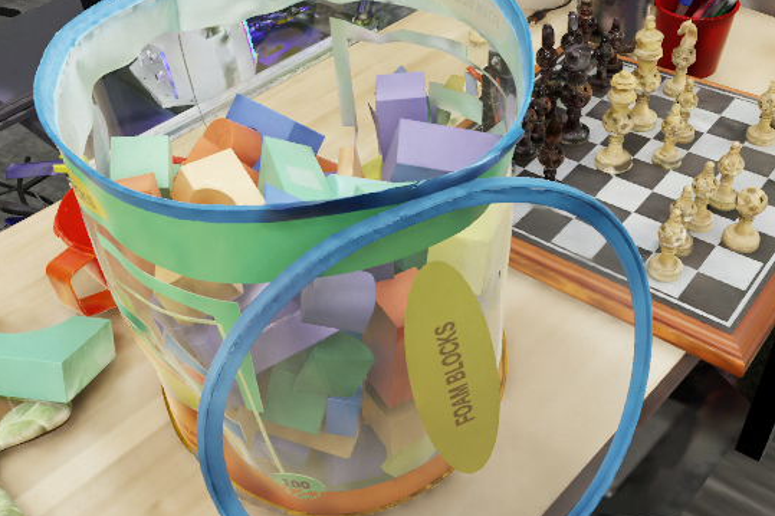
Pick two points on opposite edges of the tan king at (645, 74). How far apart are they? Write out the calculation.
Actual size ≈ 12.5 cm
Edges: (642, 132), (650, 15)
Size in pixels = √((650 − 642)² + (132 − 15)²) = 117 px
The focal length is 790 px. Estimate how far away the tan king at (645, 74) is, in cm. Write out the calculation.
Depth = focal length × actual size / size in pixels = 790 × 12.5 / 117 = 84.4 cm
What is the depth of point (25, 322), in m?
0.71
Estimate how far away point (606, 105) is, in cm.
87.4
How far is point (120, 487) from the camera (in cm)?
57.6
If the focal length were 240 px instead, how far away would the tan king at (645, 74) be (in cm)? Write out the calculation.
Depth = focal length × actual size / size in pixels = 240 × 12.5 / 117 = 25.6 cm
